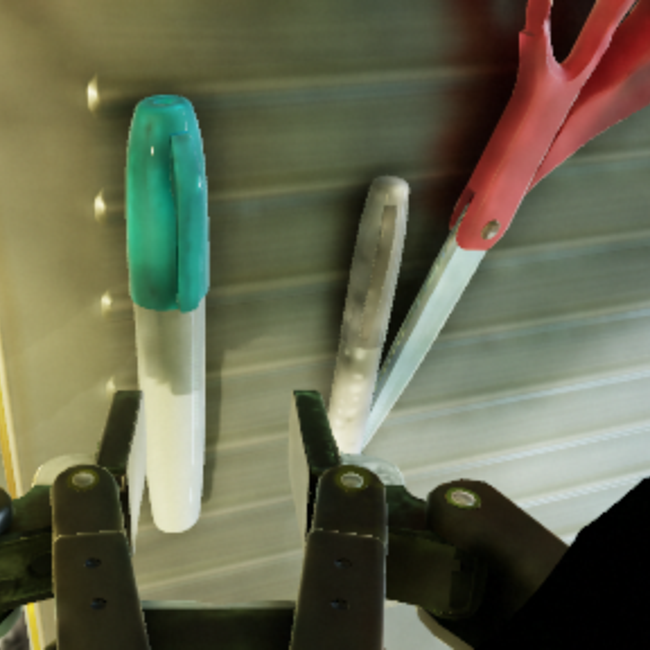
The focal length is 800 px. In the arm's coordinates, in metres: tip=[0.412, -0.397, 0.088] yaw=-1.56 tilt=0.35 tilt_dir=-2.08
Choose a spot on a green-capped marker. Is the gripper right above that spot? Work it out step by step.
Green-capped marker: at (170, 341)
Going straight down, the gripper lands at: (185, 364)
Offset right in the picture ~ -0.004 m
Offset up in the picture ~ 0.008 m
Picture right, in the arm's axes = (cos(yaw), sin(yaw)) = (cos(-1.56), sin(-1.56)) = (0.011, -1.000)
Picture up, in the arm's axes = (-sin(yaw), cos(yaw)) = (1.000, 0.011)
Move = offset right * picture right + offset up * picture up = -0.004 * (0.011, -1.000) + 0.008 * (1.000, 0.011) = (0.008, 0.004) m
New position = tip + move = (0.412, -0.397) + (0.008, 0.004) = (0.420, -0.393) m
Distance to move = sqrt(0.008**2 + 0.004**2) = 0.009 m
Lined up (within 0.02 m)? 0.009 < 0.02, so yes
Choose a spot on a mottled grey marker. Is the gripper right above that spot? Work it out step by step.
Mottled grey marker: at (375, 249)
Going straight down, the gripper lands at: (185, 364)
Offset right in the picture ~ 0.057 m
Offset up in the picture ~ 0.023 m
Picture right, in the arm's axes = (cos(yaw), sin(yaw)) = (cos(-1.56), sin(-1.56)) = (0.011, -1.000)
Picture up, in the arm's axes = (-sin(yaw), cos(yaw)) = (1.000, 0.011)
Move = offset right * picture right + offset up * picture up = 0.057 * (0.011, -1.000) + 0.023 * (1.000, 0.011) = (0.024, -0.057) m
New position = tip + move = (0.412, -0.397) + (0.024, -0.057) = (0.436, -0.454) m
Distance to move = sqrt(0.024**2 + (-0.057)**2) = 0.062 m
Lined up (within 0.02 m)? 0.062 >= 0.02, so no
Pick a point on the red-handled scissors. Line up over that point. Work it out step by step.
Red-handled scissors: at (526, 145)
Going straight down, the gripper lands at: (185, 364)
Offset right in the picture ~ 0.096 m
Offset up in the picture ~ 0.051 m
Picture right, in the arm's axes = (cos(yaw), sin(yaw)) = (cos(-1.56), sin(-1.56)) = (0.011, -1.000)
Picture up, in the arm's axes = (-sin(yaw), cos(yaw)) = (1.000, 0.011)
Move = offset right * picture right + offset up * picture up = 0.096 * (0.011, -1.000) + 0.051 * (1.000, 0.011) = (0.052, -0.095) m
New position = tip + move = (0.412, -0.397) + (0.052, -0.095) = (0.464, -0.492) m
Distance to move = sqrt(0.052**2 + (-0.095)**2) = 0.108 m
Lined up before the move (within 0.02 m)? 0.108 >= 0.02, so no
